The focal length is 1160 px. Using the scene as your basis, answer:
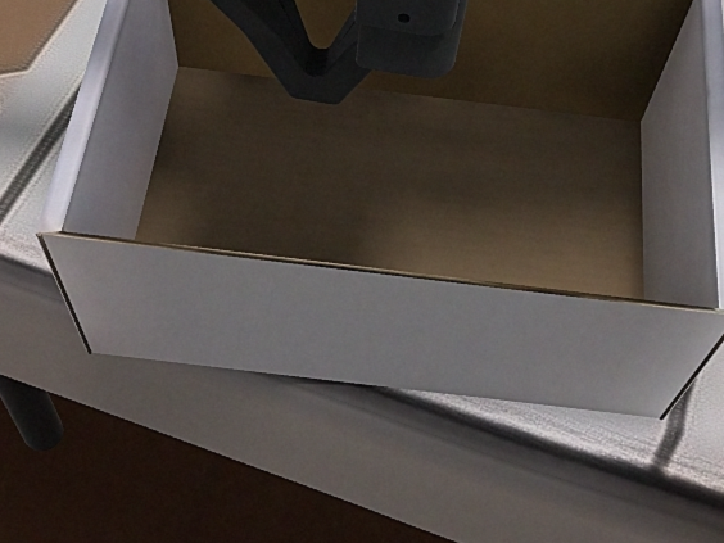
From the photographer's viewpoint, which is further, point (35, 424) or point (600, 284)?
point (35, 424)

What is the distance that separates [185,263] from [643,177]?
175mm

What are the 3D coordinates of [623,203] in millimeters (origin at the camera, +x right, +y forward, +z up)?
(90, 397, 23)

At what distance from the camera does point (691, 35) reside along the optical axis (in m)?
0.359

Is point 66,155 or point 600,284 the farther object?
point 600,284

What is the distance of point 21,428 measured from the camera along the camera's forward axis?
2.607 ft

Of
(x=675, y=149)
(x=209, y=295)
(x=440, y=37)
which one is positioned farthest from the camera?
(x=675, y=149)

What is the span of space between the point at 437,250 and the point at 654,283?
0.071 meters

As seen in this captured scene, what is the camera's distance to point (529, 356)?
1.085 feet

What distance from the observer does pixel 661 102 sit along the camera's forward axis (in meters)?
0.387

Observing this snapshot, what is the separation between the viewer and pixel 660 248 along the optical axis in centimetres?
36.5

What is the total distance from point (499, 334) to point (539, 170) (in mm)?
100

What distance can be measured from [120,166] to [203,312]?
56mm

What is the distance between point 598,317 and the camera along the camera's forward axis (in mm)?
306

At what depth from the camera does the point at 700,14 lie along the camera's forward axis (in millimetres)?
351

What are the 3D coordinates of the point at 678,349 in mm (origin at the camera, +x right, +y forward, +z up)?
(87, 317, -22)

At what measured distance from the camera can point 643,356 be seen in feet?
1.059

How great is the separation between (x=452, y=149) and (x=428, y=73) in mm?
173

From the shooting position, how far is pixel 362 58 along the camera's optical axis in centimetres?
23.2

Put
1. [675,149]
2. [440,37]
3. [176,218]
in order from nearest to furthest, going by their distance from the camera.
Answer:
[440,37] < [675,149] < [176,218]

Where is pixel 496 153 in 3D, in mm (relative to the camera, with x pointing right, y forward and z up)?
(47, 405, 41)

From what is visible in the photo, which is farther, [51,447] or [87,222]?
[51,447]

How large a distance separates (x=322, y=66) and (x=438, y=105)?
0.112 meters
